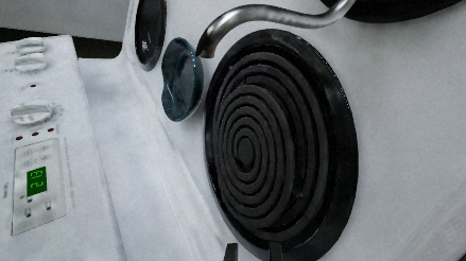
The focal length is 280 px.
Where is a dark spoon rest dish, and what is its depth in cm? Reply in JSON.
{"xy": [182, 81], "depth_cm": 44.7}
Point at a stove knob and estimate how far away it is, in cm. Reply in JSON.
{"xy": [21, 116], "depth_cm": 41.7}
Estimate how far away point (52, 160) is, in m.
0.369
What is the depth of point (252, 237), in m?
0.312
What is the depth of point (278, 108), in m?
0.252
